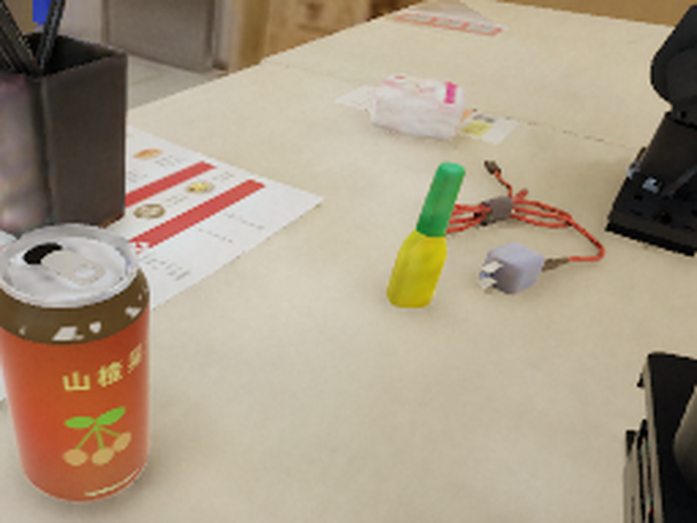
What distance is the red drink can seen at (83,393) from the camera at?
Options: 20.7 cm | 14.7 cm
20.7 cm

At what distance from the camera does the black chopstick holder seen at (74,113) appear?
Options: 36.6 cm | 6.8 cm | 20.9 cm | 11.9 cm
36.6 cm

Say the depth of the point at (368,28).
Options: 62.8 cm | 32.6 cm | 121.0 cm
121.0 cm

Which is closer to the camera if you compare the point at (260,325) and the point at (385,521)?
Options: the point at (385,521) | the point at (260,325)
the point at (385,521)

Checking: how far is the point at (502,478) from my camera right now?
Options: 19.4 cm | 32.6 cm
32.6 cm

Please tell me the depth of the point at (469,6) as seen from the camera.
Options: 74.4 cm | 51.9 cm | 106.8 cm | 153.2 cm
153.2 cm

